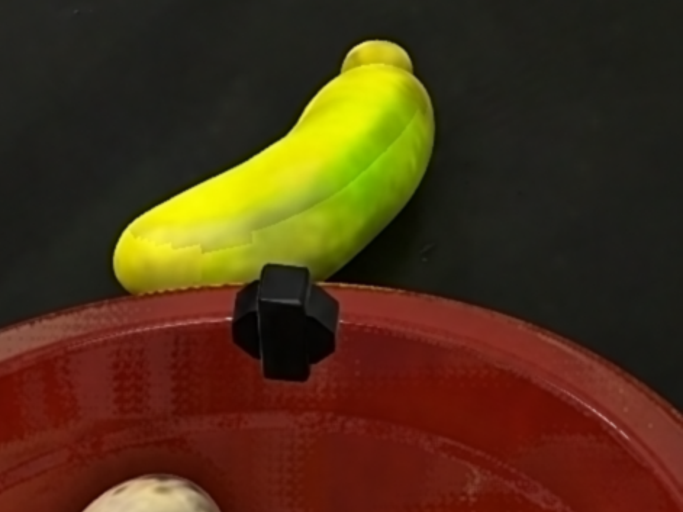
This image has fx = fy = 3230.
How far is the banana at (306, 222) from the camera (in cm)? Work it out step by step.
Actual size: about 2.8 cm
Edges: (254, 156), (340, 266)
Apparent size = sqrt((340 - 254)^2 + (266 - 156)^2) = 140 px
Distance = focal length * actual size / apparent size = 3230 * 2.8 / 140 = 64.6 cm
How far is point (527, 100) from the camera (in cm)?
70.8
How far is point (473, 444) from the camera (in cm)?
56.7
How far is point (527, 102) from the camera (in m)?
0.707
